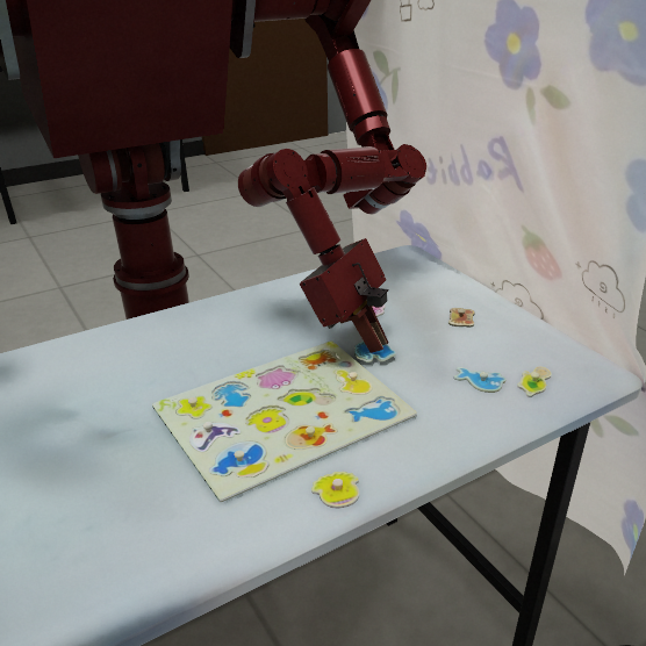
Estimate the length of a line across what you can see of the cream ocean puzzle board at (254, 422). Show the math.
Real size: about 29.4 cm
Endpoints: (185, 453), (369, 372)
Apparent size = sqrt((369 - 185)^2 + (453 - 372)^2) = 201 px
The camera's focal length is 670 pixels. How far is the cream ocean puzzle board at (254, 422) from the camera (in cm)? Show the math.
Distance = focal length * real size / apparent size = 670 * 29.4 / 201 = 98.0 cm
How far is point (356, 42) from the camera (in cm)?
121.7
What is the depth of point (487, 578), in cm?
142.4
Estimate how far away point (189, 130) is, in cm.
114.6
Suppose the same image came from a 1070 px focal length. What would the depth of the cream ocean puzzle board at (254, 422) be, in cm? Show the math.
Distance = focal length * real size / apparent size = 1070 * 29.4 / 201 = 156.5 cm
